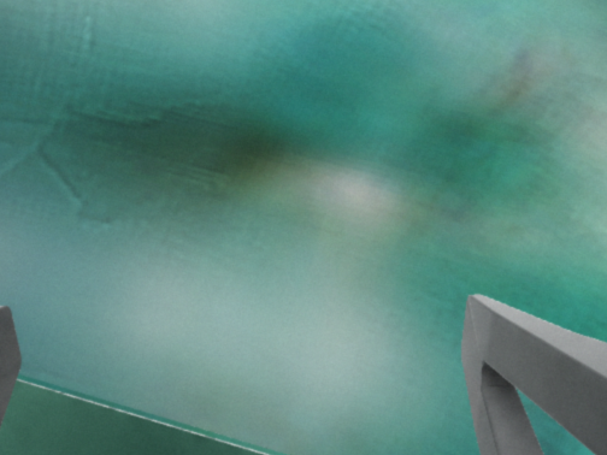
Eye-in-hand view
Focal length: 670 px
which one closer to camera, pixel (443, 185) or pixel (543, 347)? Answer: pixel (543, 347)
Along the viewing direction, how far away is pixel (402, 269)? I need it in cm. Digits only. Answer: 29.6
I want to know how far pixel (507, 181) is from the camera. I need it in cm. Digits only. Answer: 31.1
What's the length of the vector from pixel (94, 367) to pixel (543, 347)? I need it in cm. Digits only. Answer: 22.9
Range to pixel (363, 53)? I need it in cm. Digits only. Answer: 33.7
